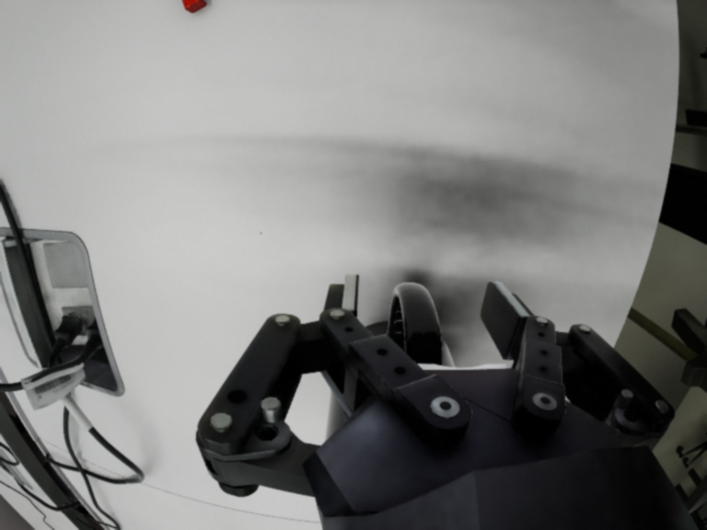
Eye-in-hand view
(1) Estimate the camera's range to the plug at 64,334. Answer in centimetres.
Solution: About 24.1cm
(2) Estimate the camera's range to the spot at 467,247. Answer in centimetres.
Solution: About 19.7cm
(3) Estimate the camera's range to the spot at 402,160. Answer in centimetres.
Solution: About 17.9cm
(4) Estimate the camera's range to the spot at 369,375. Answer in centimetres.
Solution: About 8.7cm
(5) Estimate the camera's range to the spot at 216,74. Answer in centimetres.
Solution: About 16.2cm
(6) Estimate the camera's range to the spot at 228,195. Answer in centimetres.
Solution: About 18.8cm
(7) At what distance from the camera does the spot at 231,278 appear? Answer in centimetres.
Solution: About 20.8cm
